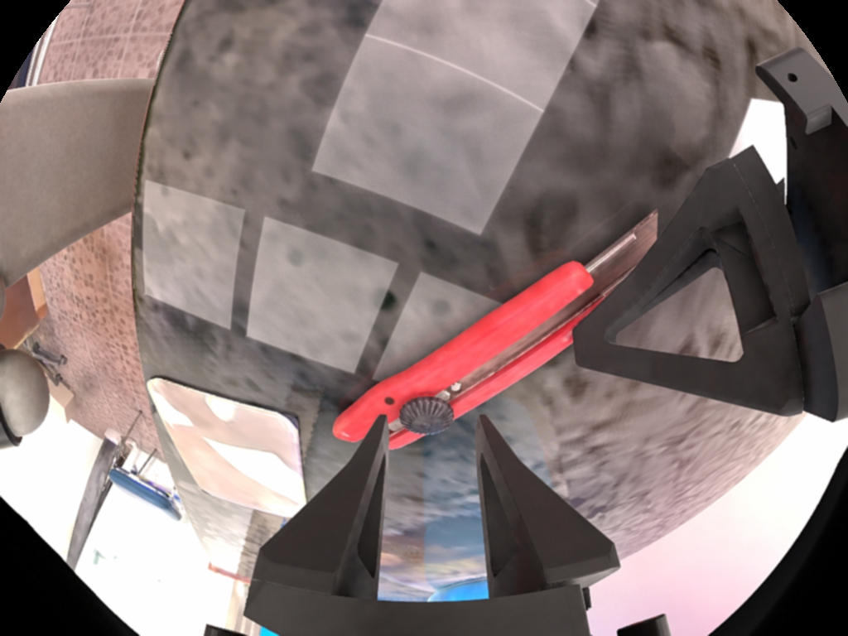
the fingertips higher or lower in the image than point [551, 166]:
lower
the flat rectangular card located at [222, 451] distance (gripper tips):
5.9 in
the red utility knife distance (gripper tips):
2.2 in
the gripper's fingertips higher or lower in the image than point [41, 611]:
higher
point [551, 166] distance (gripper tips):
4.1 in
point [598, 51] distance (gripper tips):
5.9 in
